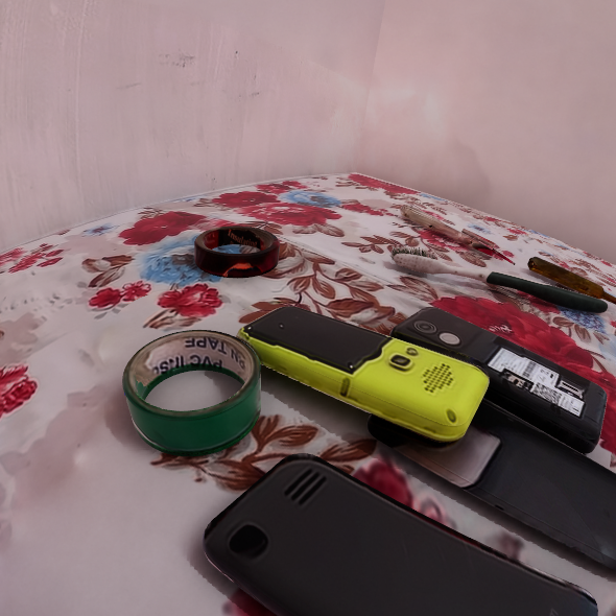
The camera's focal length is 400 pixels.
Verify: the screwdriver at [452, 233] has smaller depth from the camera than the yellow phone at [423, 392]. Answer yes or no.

no

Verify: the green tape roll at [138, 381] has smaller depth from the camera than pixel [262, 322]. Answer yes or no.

yes

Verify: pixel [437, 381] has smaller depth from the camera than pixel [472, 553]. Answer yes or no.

no

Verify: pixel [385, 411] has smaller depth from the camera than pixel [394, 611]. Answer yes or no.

no

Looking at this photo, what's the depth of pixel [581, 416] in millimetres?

135 millimetres

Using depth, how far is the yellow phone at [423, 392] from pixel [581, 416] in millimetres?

77 millimetres

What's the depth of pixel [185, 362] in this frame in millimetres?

161 millimetres

